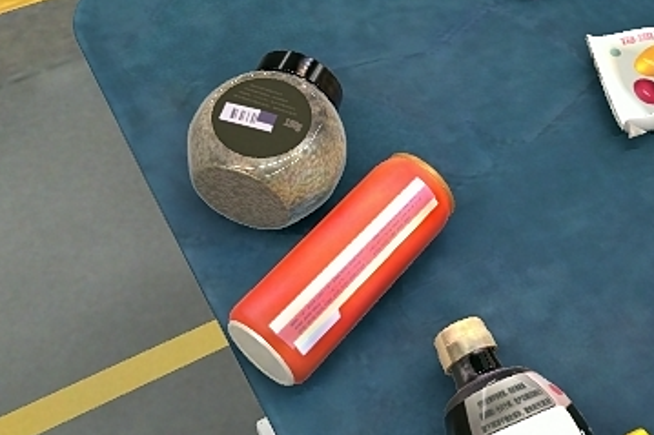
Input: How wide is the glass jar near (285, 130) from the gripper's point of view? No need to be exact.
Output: 9 cm
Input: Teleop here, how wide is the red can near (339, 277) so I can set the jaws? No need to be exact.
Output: 6 cm
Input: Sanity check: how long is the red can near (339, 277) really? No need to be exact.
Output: 15 cm
